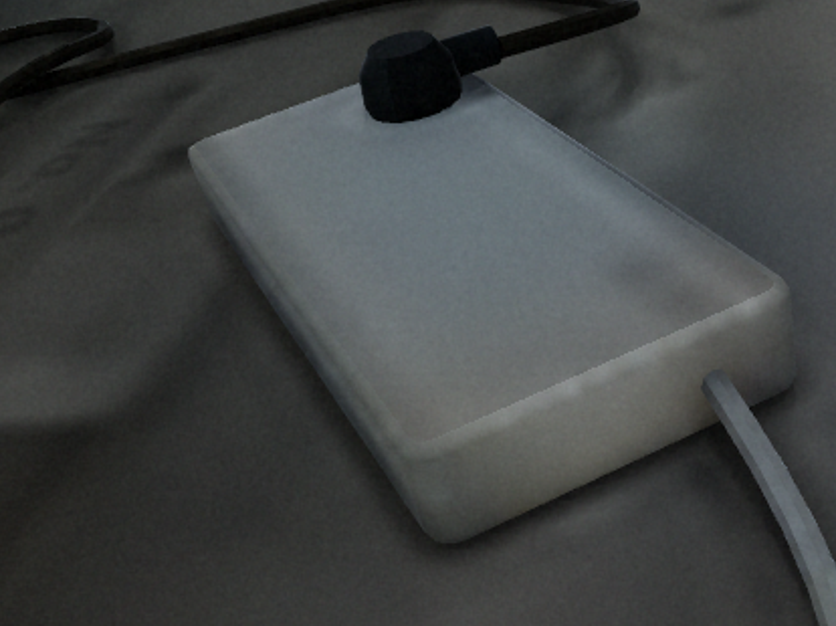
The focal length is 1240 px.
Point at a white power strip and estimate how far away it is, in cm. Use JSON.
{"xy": [445, 328], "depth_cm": 32.0}
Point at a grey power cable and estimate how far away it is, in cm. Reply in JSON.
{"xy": [800, 528], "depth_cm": 27.0}
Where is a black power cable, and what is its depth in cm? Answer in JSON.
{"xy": [536, 37], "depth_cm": 44.3}
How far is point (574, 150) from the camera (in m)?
0.39
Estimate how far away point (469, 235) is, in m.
0.36
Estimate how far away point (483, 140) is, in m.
0.41
